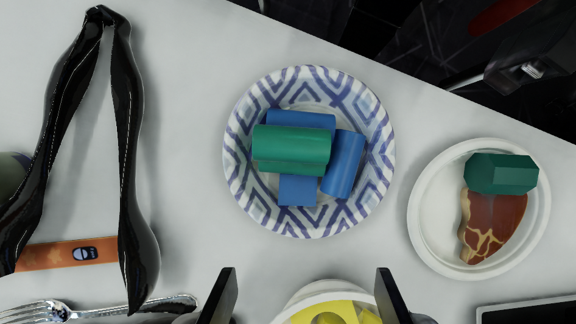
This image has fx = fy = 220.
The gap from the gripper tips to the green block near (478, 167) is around 191 millimeters.
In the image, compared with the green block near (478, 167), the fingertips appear lower.
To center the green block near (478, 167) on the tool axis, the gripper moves 165 millimeters right and 36 millimeters up.
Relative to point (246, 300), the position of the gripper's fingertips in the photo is higher.
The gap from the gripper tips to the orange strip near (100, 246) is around 223 millimeters.
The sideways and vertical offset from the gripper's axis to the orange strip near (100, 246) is 206 millimeters left and 42 millimeters down.
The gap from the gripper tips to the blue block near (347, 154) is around 98 millimeters.
